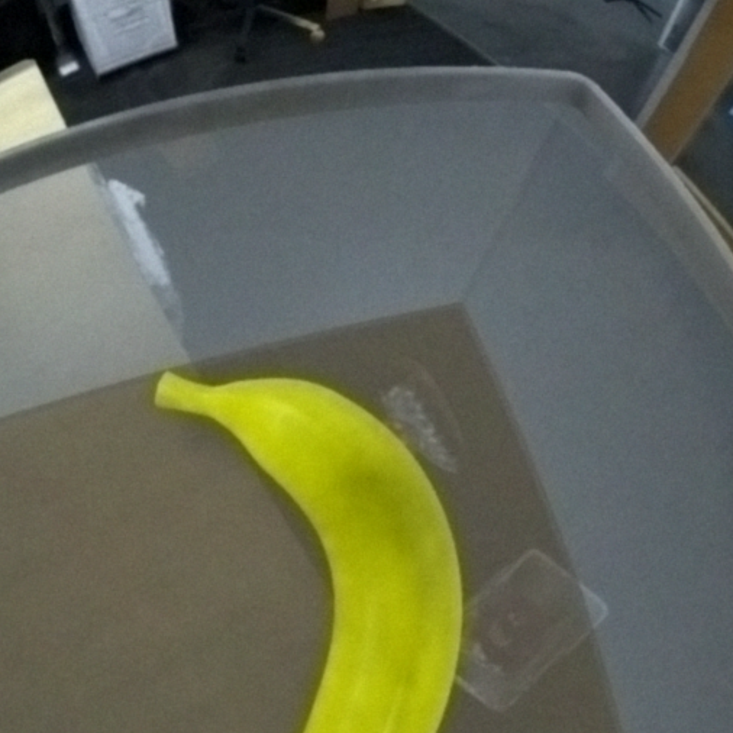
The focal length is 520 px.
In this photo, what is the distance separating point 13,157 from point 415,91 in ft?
0.282

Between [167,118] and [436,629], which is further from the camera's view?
[436,629]

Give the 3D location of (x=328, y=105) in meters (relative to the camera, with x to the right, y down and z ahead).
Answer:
(-0.007, -0.057, 0.103)

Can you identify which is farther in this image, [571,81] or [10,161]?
[571,81]

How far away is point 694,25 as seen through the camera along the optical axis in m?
1.202

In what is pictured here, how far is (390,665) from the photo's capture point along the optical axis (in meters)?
0.118

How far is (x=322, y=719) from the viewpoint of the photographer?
0.116m

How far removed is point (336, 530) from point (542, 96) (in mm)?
128

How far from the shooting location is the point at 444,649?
0.410 ft

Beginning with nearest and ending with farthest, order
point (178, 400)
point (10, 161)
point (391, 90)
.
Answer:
point (10, 161) → point (391, 90) → point (178, 400)

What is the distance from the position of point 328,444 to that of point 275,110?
3.46 inches

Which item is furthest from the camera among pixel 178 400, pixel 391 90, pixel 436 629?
pixel 178 400

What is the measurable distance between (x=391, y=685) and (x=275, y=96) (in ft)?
0.461

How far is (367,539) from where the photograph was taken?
0.438 ft

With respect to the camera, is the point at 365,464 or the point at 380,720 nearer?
the point at 380,720

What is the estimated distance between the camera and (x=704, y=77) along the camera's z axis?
4.199ft

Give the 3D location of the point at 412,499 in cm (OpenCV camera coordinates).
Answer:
(1.3, 3.6, 14.0)

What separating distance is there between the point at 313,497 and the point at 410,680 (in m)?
0.057

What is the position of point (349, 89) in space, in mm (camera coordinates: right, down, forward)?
(-3, -60, 101)

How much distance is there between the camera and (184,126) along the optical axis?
0.313 feet

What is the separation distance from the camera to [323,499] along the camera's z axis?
141 millimetres

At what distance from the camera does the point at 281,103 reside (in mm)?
99

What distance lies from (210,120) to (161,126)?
0.010 m
